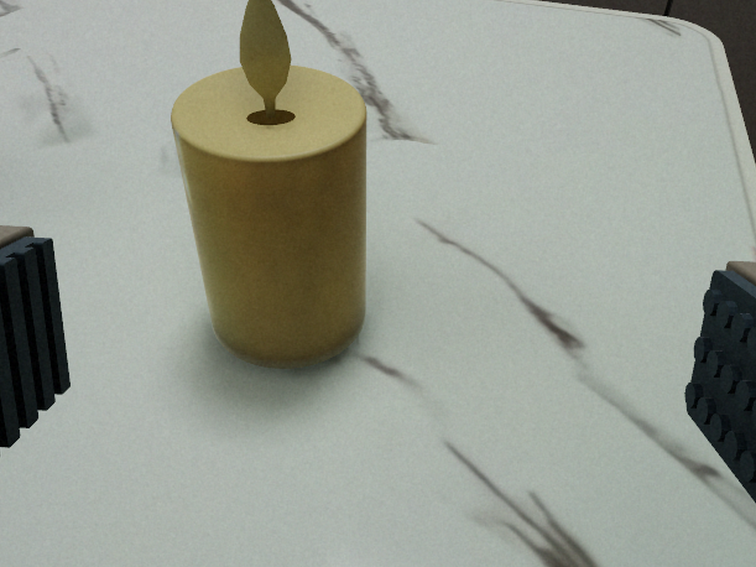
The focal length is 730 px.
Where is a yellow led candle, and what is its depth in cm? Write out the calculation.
Position in the image: (234, 129)
Edges: (246, 4), (318, 362)
Apparent span = sqrt((318 - 246)^2 + (362 - 4)^2) = 365 px
Physical span: about 9.9 cm
Distance from the camera = focal length * physical span / apparent span = 730 * 9.9 / 365 = 19.8 cm
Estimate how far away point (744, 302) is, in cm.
7.9
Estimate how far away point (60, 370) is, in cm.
8.8
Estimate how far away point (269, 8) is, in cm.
16.8
